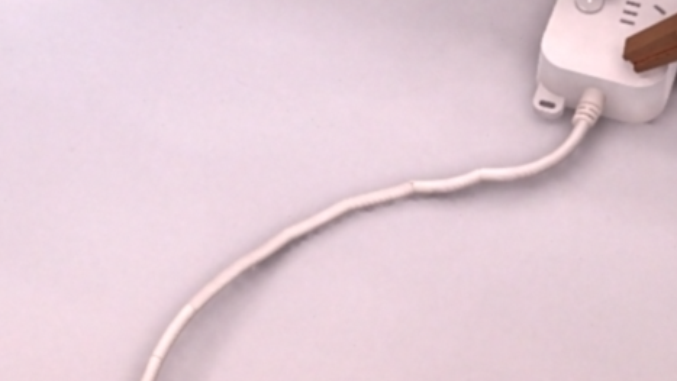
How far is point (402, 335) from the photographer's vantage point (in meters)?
1.022

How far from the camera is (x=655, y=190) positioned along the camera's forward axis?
1.065 m

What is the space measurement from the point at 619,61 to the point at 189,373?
273 mm

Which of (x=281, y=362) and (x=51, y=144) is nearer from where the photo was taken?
(x=281, y=362)

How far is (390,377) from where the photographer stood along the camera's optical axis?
100.9 cm

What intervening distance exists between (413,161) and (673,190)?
0.439 ft

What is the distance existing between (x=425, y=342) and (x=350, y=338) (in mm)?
37

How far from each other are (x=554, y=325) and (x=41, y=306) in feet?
0.832

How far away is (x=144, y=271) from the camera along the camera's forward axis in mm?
1049

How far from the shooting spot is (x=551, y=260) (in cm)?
104.3

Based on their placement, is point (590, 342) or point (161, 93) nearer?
point (590, 342)

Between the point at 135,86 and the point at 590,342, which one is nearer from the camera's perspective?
the point at 590,342

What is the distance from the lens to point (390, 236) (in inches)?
41.54

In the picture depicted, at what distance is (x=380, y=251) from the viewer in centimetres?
105.0

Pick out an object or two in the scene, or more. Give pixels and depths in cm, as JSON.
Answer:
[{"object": "white power cord", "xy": [328, 215], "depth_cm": 105.6}]

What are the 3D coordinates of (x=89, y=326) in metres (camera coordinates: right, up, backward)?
(-0.123, -0.067, -1.032)

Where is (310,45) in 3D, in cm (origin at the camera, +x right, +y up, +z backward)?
(-1.5, 7.8, -112.7)

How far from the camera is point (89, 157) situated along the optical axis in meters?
1.091
